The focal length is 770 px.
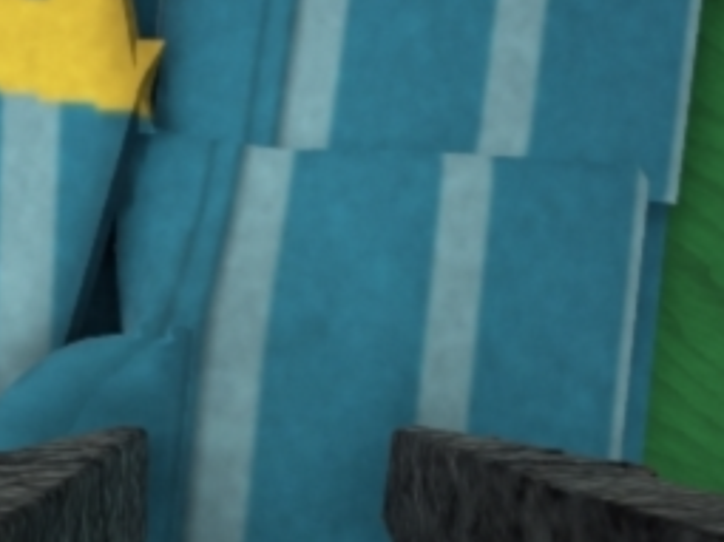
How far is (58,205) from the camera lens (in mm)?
95

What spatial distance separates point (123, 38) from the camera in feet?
0.33

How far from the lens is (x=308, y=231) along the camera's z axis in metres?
0.10

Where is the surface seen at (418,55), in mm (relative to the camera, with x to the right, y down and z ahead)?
(5, -28, 110)

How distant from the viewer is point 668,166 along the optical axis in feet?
0.38

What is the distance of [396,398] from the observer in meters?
0.10

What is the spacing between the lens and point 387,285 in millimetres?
104

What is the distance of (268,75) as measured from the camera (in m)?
0.10

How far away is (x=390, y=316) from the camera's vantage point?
0.10 metres

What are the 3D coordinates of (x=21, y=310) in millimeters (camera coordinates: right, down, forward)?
(-44, 5, 92)

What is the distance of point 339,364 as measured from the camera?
0.10 m
